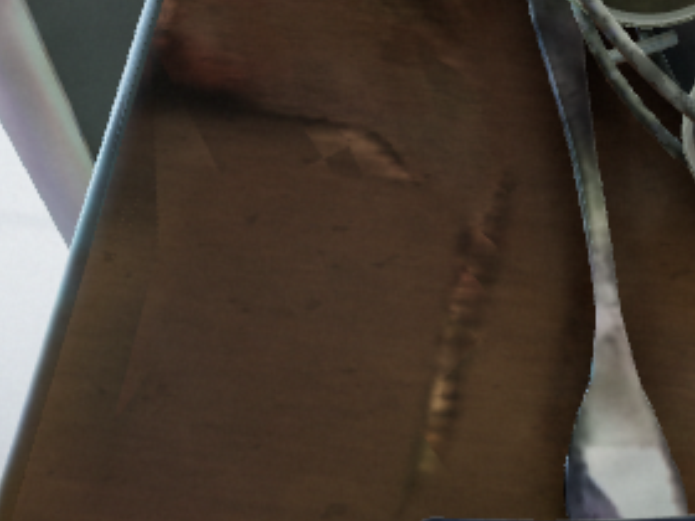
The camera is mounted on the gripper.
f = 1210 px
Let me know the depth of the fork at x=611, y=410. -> 8.3 inches
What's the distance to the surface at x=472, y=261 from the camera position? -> 9.3 inches
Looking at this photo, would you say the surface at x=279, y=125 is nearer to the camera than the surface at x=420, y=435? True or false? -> false
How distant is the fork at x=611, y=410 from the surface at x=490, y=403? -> 0.9 inches
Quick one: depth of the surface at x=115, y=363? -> 9.0 inches
